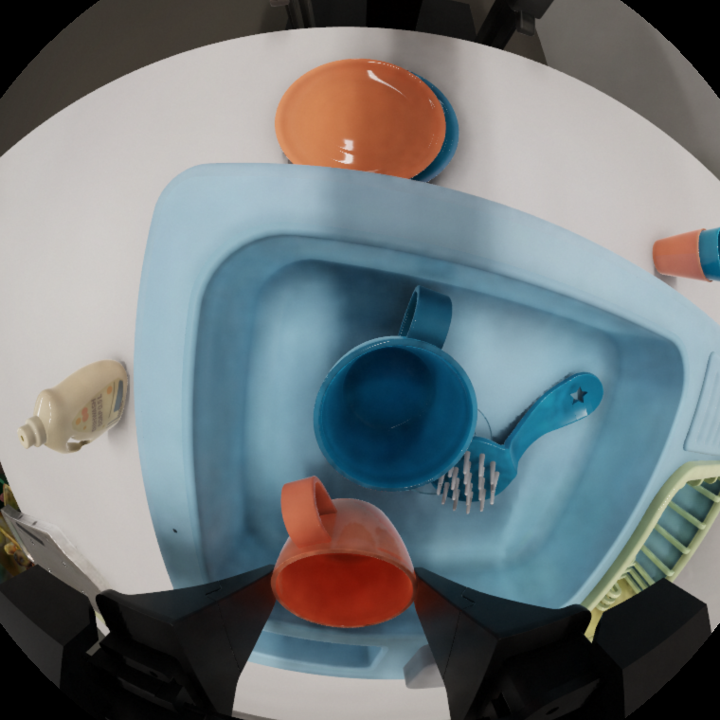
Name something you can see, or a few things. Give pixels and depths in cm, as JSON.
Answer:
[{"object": "blue mug", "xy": [412, 408], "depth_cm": 14.2}, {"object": "soap bottle", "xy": [60, 409], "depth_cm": 11.5}, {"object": "orange cup", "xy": [686, 263], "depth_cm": 12.6}, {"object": "orange mug", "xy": [355, 586], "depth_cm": 12.3}, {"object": "yellow dish rack", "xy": [617, 576], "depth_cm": 9.6}, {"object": "blue toy dish brush", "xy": [490, 458], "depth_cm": 13.0}]

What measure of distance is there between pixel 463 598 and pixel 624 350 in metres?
0.14

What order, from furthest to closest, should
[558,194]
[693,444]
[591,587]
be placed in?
[558,194], [591,587], [693,444]

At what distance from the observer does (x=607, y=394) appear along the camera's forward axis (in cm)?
13.6

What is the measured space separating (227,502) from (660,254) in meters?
0.34

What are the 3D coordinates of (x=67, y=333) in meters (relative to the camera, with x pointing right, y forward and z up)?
(-0.248, 0.175, 0.022)

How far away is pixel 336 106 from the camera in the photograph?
14.0 centimetres

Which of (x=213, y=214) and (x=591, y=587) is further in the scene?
(x=591, y=587)

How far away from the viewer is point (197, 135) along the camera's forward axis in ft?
0.49

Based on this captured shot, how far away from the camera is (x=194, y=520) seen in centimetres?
9.3

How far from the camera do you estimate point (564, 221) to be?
16.1 centimetres

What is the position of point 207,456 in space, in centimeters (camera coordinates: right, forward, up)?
(-5.6, 9.9, -3.5)

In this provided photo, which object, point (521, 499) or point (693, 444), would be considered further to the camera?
point (521, 499)

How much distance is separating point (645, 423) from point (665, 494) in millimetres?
41

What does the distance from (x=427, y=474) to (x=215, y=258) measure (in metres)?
0.10

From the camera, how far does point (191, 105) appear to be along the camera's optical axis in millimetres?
143

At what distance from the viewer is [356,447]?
0.13 metres

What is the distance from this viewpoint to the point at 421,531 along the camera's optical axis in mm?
161
